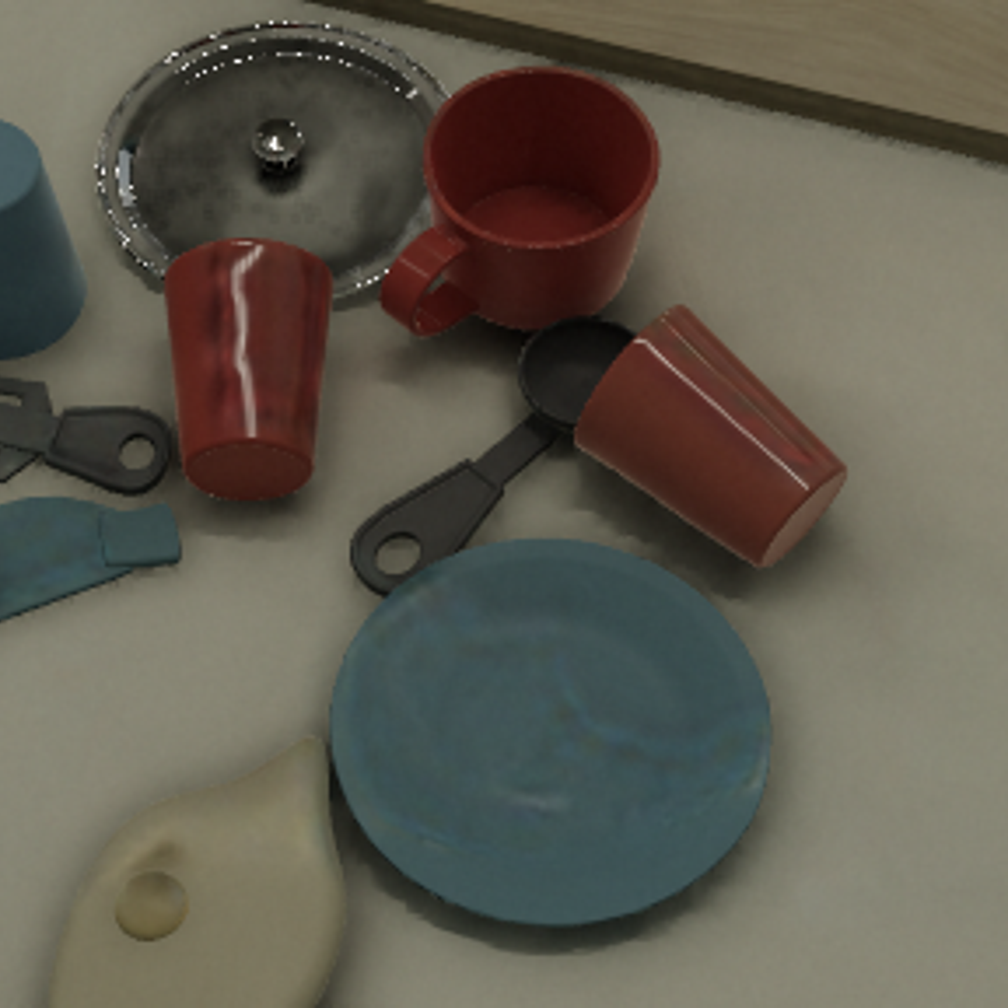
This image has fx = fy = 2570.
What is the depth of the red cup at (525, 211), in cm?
64.7
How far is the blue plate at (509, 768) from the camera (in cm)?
57.8
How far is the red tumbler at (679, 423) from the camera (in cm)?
61.2
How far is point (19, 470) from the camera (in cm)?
64.5
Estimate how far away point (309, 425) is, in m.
0.62
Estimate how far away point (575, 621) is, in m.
0.60
